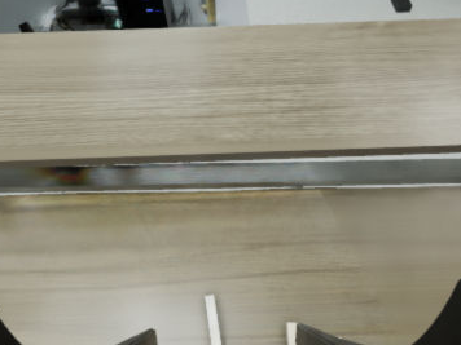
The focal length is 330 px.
For alignment with the spot at (112, 177), the direction of travel is left.
The forward distance from the fingertips along the gripper's pointing direction to the spot at (112, 177) is 30.2 centimeters.
